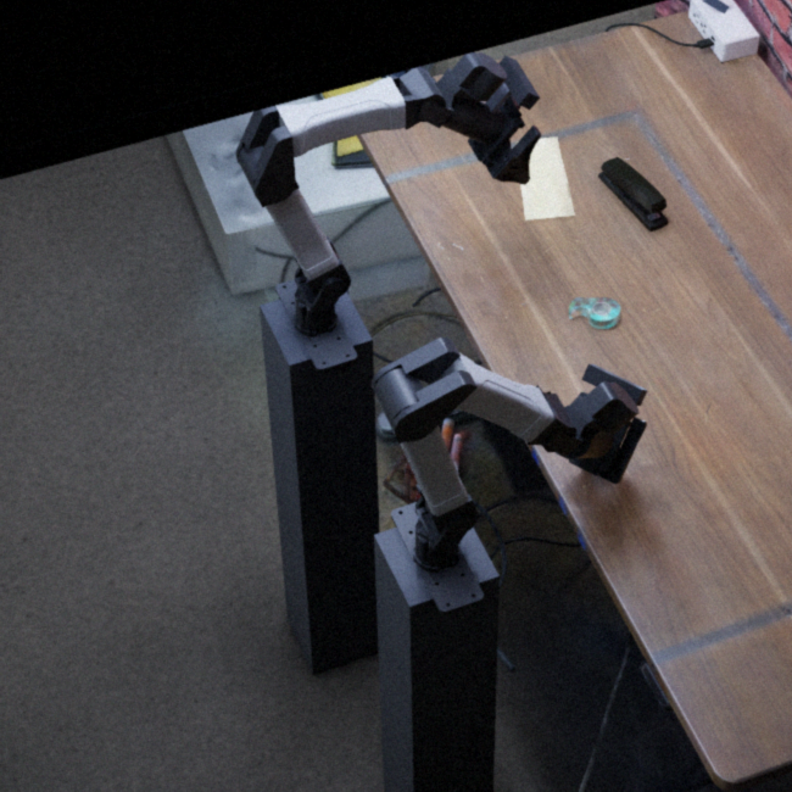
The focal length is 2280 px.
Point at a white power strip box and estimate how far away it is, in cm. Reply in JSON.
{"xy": [731, 45], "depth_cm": 404.0}
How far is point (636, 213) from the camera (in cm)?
379.3
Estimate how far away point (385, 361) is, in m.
4.73
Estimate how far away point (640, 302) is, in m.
3.67
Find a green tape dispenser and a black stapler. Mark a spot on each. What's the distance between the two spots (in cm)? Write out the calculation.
Green tape dispenser: at (609, 308), depth ≈ 363.5 cm
Black stapler: at (646, 201), depth ≈ 375.4 cm
Difference in the image plane ≈ 19.0 cm
Depth difference = 375.4 - 363.5 = 11.9 cm
Distance = sqrt(difference in the image plane^2 + depth difference^2) = sqrt(19.0^2 + 11.9^2) = 22.4 cm
